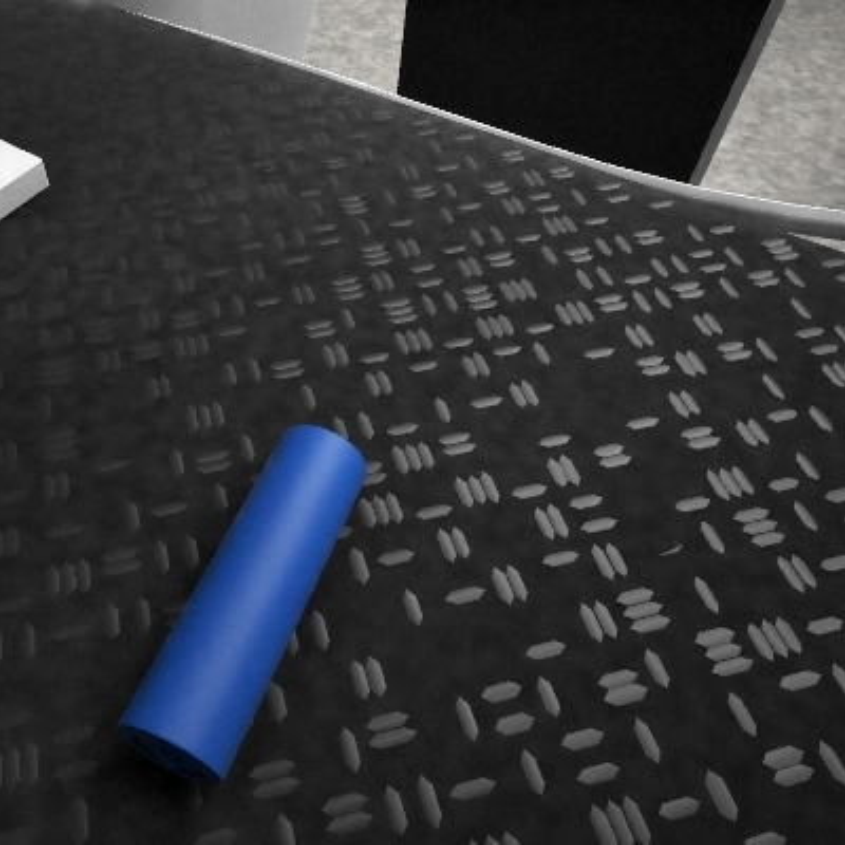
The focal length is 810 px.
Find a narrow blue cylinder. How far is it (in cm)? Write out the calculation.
Position in the image: (243, 626)
Endpoints: (163, 766), (331, 430)
Apparent size = √((331 - 163)² + (766 - 430)²) = 376 px
True size ≈ 5.0 cm
Distance from the camera = focal length × true size / apparent size = 810 × 5.0 / 376 = 10.8 cm
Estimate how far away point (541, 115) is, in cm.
35.9
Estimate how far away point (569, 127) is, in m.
0.356
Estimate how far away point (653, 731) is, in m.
0.108
